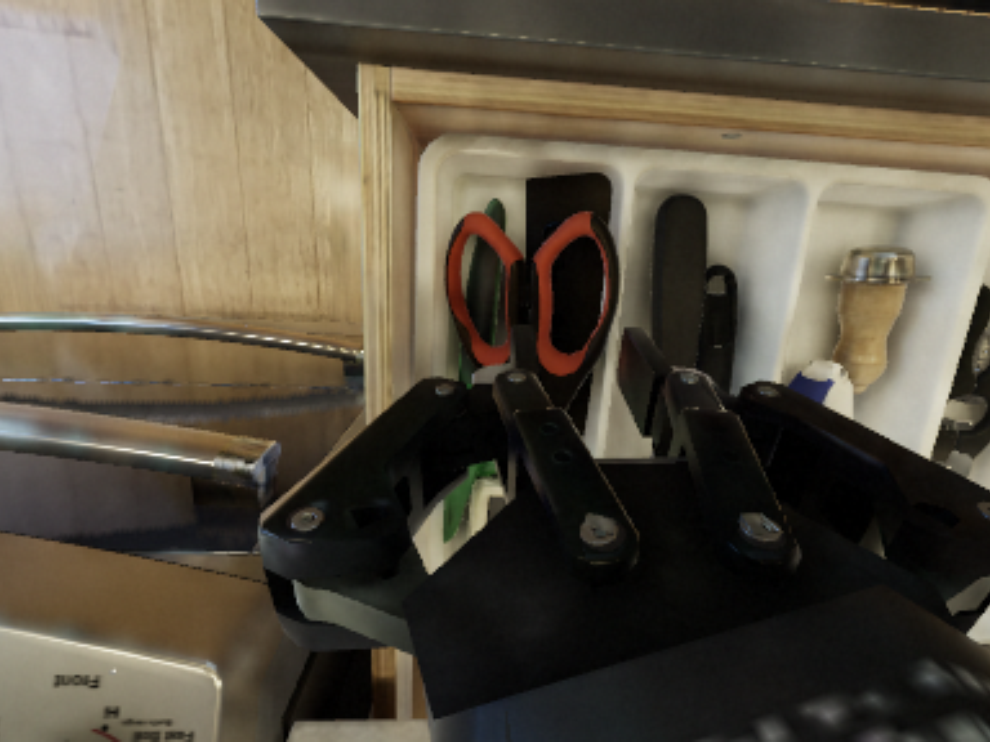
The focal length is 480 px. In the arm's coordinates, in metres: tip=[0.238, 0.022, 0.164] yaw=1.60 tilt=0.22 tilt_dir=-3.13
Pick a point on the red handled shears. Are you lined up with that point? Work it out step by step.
Red handled shears: at (560, 392)
Spot straight below the gripper: (548, 318)
Gap right in the image ≈ 0.007 m
Gap up in the image ≈ -0.038 m
Image right, in the arm's axes = (cos(yaw), sin(yaw)) = (cos(1.60), sin(1.60)) = (-0.029, 1.000)
Image up, in the arm's axes = (-sin(yaw), cos(yaw)) = (-1.000, -0.029)
Move = gap right × image right + gap up × image up = 0.007 × (-0.029, 1.000) + (-0.038) × (-1.000, -0.029) = (0.038, 0.008) m
Goal = tip + move = (0.238, 0.022) + (0.038, 0.008) = (0.276, 0.030) m
Distance to move = √(0.038² + 0.008²) = 0.039 m
Lined up (within 0.02 m)? 0.039 ≥ 0.02, so no
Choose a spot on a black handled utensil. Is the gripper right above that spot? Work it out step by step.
Black handled utensil: at (674, 248)
Spot straight below the gripper: (548, 318)
Gap right in the image ≈ 0.069 m
Gap up in the image ≈ 0.036 m
Image right, in the arm's axes = (cos(yaw), sin(yaw)) = (cos(1.60), sin(1.60)) = (-0.029, 1.000)
Image up, in the arm's axes = (-sin(yaw), cos(yaw)) = (-1.000, -0.029)
Move = gap right × image right + gap up × image up = 0.069 × (-0.029, 1.000) + 0.036 × (-1.000, -0.029) = (-0.038, 0.068) m
Goal = tip + move = (0.238, 0.022) + (-0.038, 0.068) = (0.200, 0.090) m
Distance to move = √((-0.038)² + 0.068²) = 0.078 m
Lined up (within 0.02 m)? 0.078 ≥ 0.02, so no
